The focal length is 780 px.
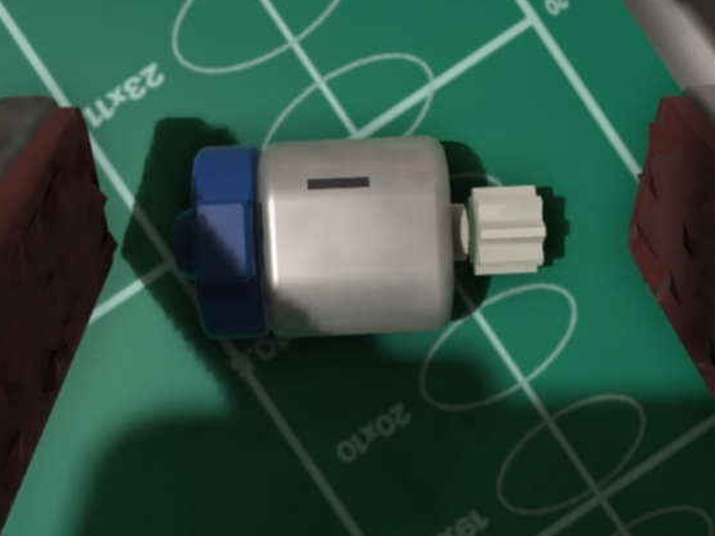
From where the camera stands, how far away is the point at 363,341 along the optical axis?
0.089m

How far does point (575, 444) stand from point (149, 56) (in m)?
0.066

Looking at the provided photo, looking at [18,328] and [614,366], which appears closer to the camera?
[18,328]

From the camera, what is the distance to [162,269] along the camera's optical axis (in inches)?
3.50

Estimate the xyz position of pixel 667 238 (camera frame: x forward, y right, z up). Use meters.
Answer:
(0.067, 0.027, 0.003)

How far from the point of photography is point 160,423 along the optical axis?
0.293 ft

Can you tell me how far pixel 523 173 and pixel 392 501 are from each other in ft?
0.133

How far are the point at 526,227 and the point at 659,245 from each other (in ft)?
0.043

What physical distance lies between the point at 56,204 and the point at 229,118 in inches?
1.26

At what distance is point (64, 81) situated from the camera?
0.088 m

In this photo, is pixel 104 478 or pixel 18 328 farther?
pixel 104 478

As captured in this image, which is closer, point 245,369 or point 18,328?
point 18,328

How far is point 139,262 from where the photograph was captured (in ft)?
0.292

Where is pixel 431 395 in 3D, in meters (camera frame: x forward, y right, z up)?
(0.089, 0.009, -0.015)

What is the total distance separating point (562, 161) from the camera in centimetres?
8.9

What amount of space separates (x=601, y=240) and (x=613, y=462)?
0.084 ft

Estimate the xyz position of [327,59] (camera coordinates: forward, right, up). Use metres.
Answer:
(0.089, -0.003, 0.024)

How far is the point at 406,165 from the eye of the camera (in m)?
0.076

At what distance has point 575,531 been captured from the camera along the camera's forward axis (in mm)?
90

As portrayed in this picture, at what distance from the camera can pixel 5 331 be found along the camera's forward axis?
0.052 meters

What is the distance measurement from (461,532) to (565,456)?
0.015 m
